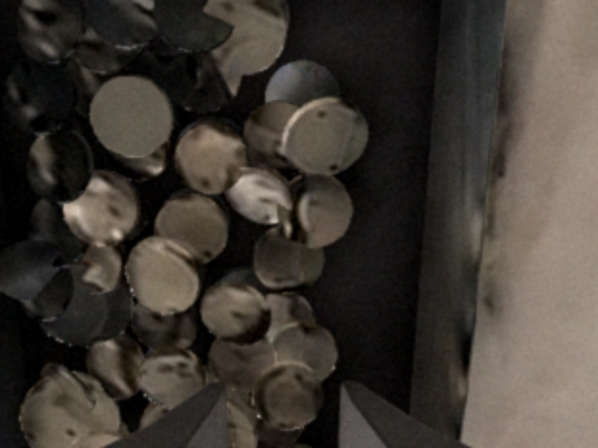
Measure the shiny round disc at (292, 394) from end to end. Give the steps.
Actual span ≈ 1.4 cm
Edge pixels: (252, 394), (322, 394)
Span in the image = 322 − 252 = 70 px
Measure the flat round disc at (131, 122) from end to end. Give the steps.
Actual span ≈ 1.4 cm
Edge pixels: (131, 74), (131, 157)
Span in the image = 157 − 74 = 83 px
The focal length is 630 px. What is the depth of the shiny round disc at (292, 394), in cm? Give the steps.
Distance from the camera = focal length × actual span / span in the image = 630 × 1.4 / 70 = 12.6 cm
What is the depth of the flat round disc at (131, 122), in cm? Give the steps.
Distance from the camera = focal length × actual span / span in the image = 630 × 1.4 / 83 = 10.6 cm
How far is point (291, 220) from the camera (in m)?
0.11
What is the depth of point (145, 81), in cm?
10.3
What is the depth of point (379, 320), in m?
0.12
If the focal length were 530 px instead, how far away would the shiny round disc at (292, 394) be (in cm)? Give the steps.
Distance from the camera = focal length × actual span / span in the image = 530 × 1.4 / 70 = 10.6 cm
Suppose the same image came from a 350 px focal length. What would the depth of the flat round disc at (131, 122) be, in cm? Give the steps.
Distance from the camera = focal length × actual span / span in the image = 350 × 1.4 / 83 = 5.9 cm
